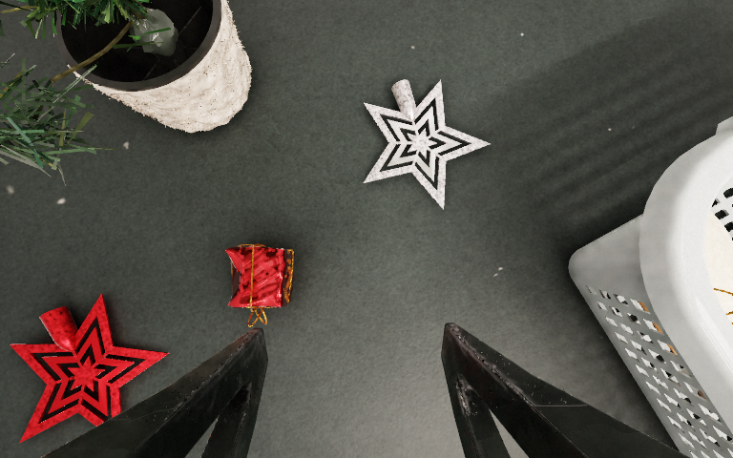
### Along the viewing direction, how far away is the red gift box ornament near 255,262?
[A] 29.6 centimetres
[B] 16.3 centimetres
B

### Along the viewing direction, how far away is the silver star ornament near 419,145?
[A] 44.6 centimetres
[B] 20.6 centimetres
B

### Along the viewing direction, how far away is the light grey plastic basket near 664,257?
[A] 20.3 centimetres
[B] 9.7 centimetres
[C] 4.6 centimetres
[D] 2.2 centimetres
B

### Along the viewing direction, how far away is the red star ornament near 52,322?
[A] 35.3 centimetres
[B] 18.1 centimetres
B

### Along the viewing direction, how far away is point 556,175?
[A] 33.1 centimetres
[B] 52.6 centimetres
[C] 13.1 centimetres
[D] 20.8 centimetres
D

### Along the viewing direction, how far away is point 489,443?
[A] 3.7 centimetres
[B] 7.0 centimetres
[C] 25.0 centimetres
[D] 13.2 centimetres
B

